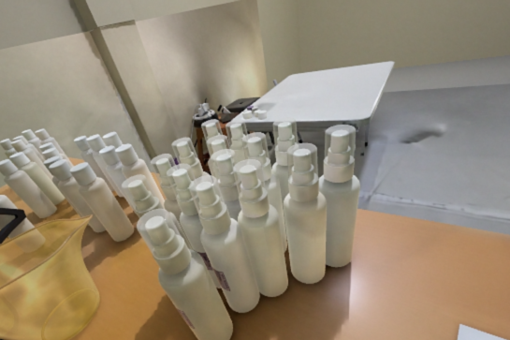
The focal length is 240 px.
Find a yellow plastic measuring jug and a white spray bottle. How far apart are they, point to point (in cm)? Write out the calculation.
Yellow plastic measuring jug: pixel (53, 298), depth ≈ 23.2 cm
White spray bottle: pixel (299, 211), depth ≈ 19.7 cm
Difference in the image plane ≈ 24.6 cm
Depth difference = 23.2 - 19.7 = 3.5 cm
Straight-line distance = sqrt(difference in the image plane^2 + depth difference^2) = sqrt(24.6^2 + 3.5^2) = 24.8 cm
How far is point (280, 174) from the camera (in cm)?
25.0
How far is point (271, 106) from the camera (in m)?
1.397
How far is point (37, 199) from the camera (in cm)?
50.0
